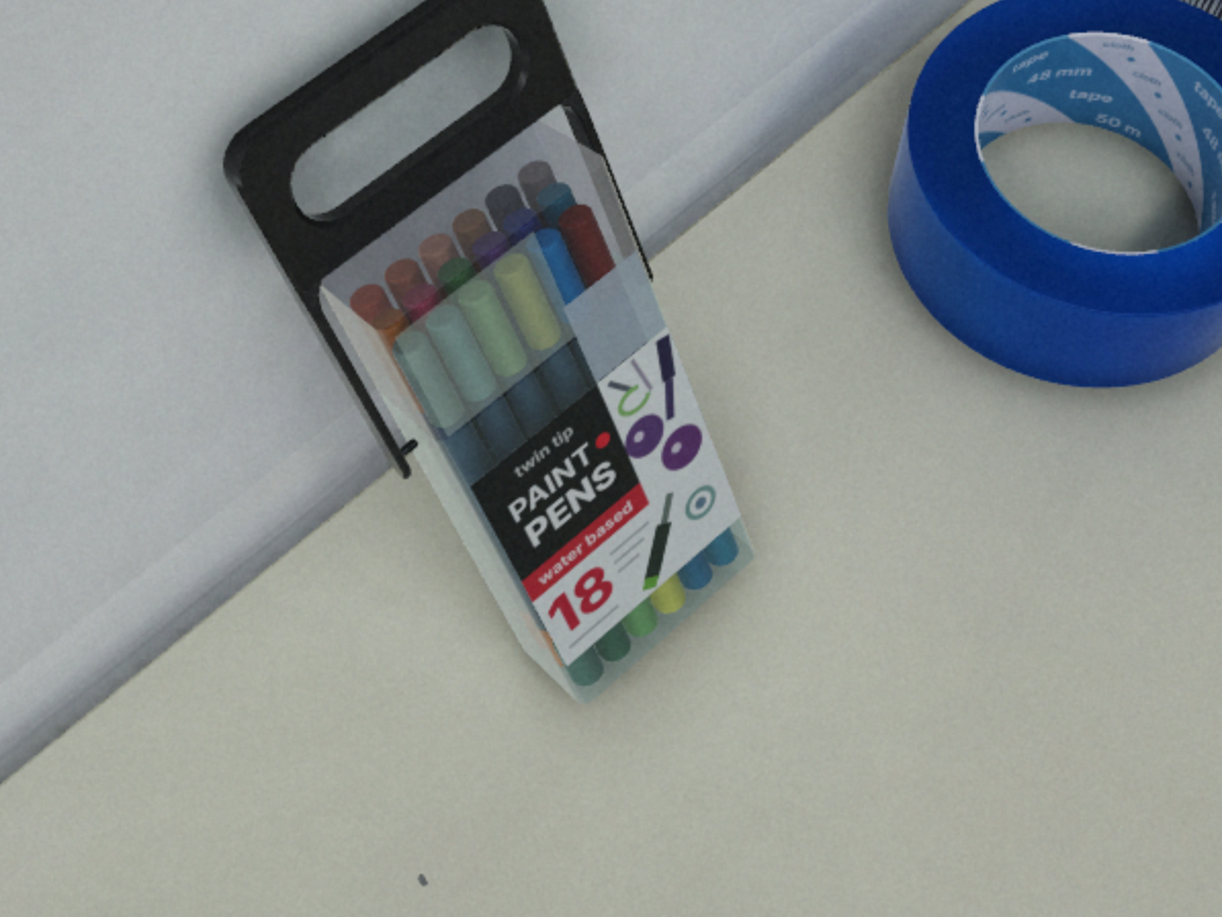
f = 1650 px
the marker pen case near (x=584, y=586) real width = 3.0 inches
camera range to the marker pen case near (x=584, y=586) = 17.0 inches
